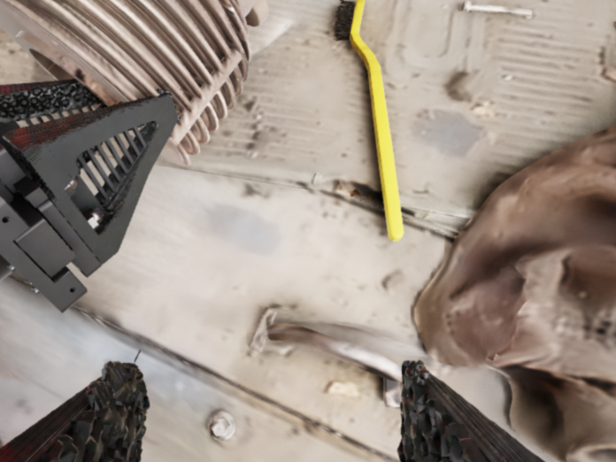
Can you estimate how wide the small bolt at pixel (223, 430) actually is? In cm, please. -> 1.5
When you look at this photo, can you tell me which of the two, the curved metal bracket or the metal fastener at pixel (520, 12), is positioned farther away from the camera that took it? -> metal fastener
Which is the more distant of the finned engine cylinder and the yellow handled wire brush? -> yellow handled wire brush
